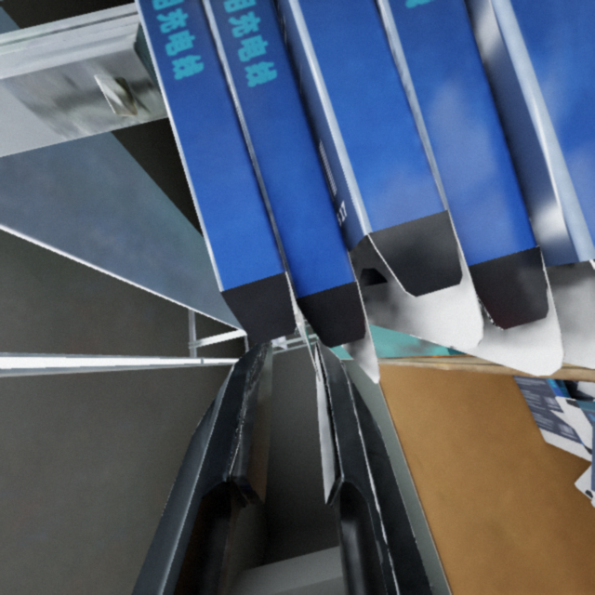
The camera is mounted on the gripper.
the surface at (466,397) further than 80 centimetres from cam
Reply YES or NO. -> NO
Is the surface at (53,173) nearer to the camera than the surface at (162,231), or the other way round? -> The surface at (53,173)
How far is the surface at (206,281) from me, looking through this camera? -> 82.0 centimetres
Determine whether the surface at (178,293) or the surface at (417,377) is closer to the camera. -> The surface at (417,377)
